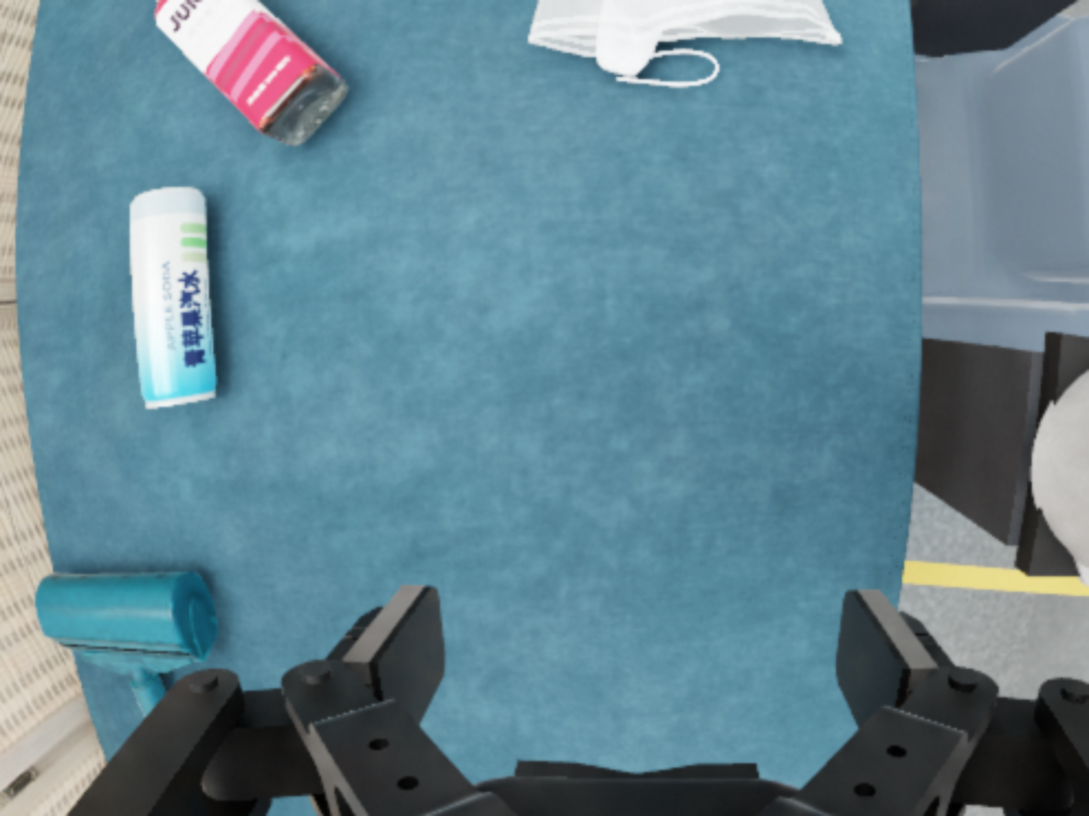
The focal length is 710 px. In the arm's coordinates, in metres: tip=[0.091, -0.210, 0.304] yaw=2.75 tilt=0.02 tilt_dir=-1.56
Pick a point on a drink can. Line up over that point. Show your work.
Drink can: at (177, 243)
Spot straight below the gripper: (647, 418)
Gap right in the picture ≈ -0.305 m
Gap up in the picture ≈ 0.131 m
Picture right, in the arm's axes = (cos(yaw), sin(yaw)) = (cos(2.75), sin(2.75)) = (-0.924, 0.382)
Picture up, in the arm's axes = (-sin(yaw), cos(yaw)) = (-0.382, -0.924)
Move = gap right × picture right + gap up × picture up = -0.305 × (-0.924, 0.382) + 0.131 × (-0.382, -0.924) = (0.232, -0.238) m
New position = tip + move = (0.091, -0.210) + (0.232, -0.238) = (0.323, -0.448) m
Distance to move = √(0.232² + (-0.238)²) = 0.332 m
Lined up before the move (within 0.02 m)? 0.332 ≥ 0.02, so no
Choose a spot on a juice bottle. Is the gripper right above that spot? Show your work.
Juice bottle: at (284, 75)
Spot straight below the gripper: (647, 418)
Gap right in the picture ≈ -0.217 m
Gap up in the picture ≈ 0.226 m
Picture right, in the arm's axes = (cos(yaw), sin(yaw)) = (cos(2.75), sin(2.75)) = (-0.924, 0.382)
Picture up, in the arm's axes = (-sin(yaw), cos(yaw)) = (-0.382, -0.924)
Move = gap right × picture right + gap up × picture up = -0.217 × (-0.924, 0.382) + 0.226 × (-0.382, -0.924) = (0.114, -0.292) m
New position = tip + move = (0.091, -0.210) + (0.114, -0.292) = (0.205, -0.502) m
Distance to move = √(0.114² + (-0.292)²) = 0.313 m
Lined up (within 0.02 m)? 0.313 ≥ 0.02, so no
